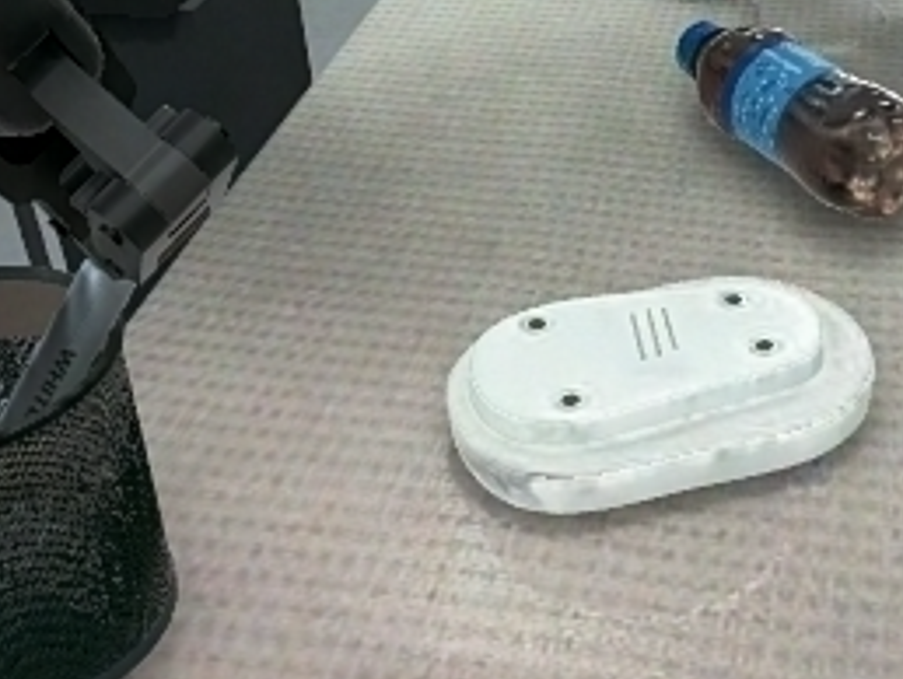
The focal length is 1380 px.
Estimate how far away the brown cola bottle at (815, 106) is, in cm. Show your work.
Real span ≈ 4.9 cm
Opposite edges: (778, 164), (840, 70)
Span in the image = √((840 − 778)² + (164 − 70)²) = 113 px
Depth = focal length × real span / span in the image = 1380 × 4.9 / 113 = 59.8 cm
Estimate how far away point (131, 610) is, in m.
0.400
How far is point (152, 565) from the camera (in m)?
0.408
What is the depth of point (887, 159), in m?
0.580
